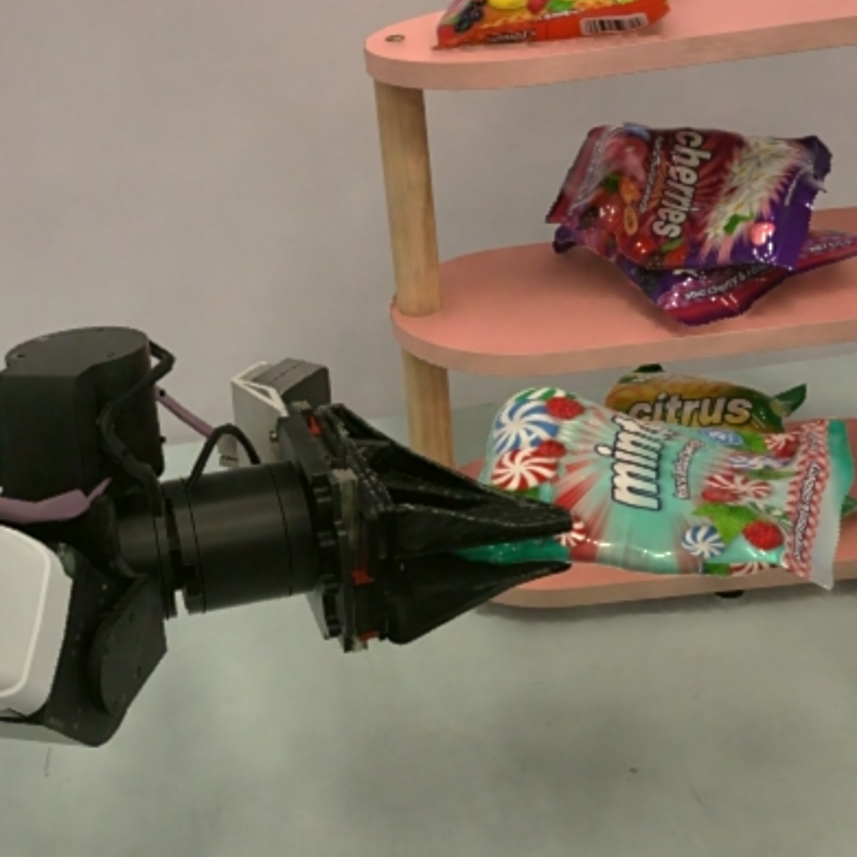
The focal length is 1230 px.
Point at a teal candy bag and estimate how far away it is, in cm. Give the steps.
Location: (616, 463)
Edges: (480, 471), (839, 510)
Size in the image = √((839 - 480)² + (510 - 471)²) = 361 px
Real size ≈ 14.5 cm
Distance from the camera = focal length · real size / size in the image = 1230 · 14.5 / 361 = 49.4 cm
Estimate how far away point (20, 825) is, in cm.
69.4
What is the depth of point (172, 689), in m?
0.785
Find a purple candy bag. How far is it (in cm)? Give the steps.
Location: (630, 176)
Edges: (559, 189), (812, 207)
Size in the image = √((812 - 559)² + (207 - 189)²) = 254 px
Real size ≈ 14.6 cm
Distance from the camera = focal length · real size / size in the image = 1230 · 14.6 / 254 = 70.7 cm
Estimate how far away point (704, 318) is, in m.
0.708
